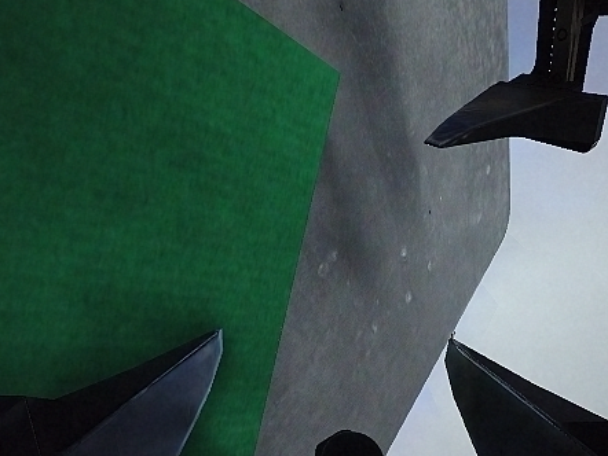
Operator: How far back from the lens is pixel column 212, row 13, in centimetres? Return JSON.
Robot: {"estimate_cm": 13}
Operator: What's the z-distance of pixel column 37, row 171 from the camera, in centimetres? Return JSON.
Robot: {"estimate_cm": 11}
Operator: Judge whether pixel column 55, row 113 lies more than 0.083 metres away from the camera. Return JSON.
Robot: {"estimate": true}
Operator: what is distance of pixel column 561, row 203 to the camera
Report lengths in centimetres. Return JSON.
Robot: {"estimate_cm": 72}
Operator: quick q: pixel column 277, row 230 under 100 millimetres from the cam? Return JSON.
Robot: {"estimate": false}
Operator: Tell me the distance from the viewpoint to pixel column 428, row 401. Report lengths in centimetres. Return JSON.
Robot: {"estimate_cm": 50}
